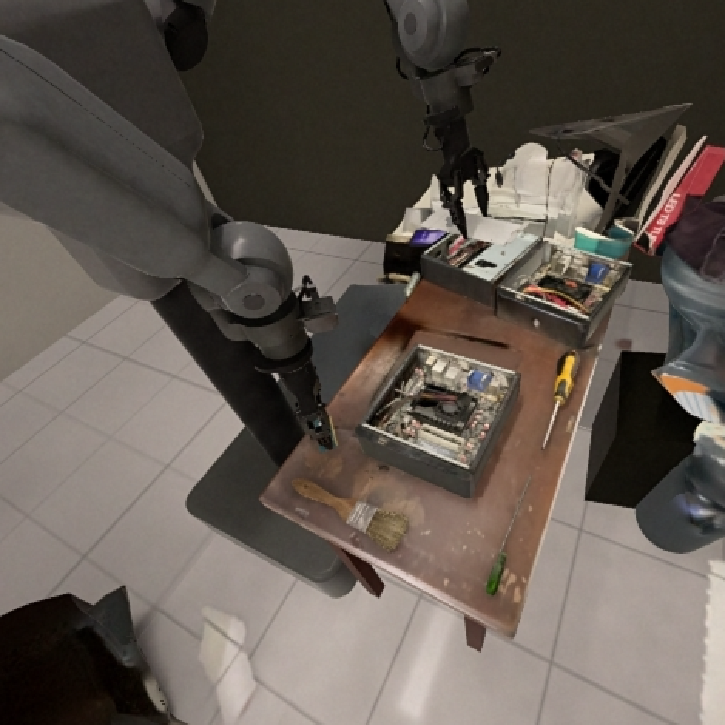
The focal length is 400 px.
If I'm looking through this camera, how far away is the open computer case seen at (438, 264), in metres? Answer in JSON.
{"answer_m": 0.881}
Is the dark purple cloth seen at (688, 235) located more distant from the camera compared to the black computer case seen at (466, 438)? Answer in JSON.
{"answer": true}
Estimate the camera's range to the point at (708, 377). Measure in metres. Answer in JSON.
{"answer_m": 0.737}
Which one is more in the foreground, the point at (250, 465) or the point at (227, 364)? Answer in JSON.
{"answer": "point at (227, 364)"}
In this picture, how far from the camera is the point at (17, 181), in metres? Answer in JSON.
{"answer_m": 0.292}
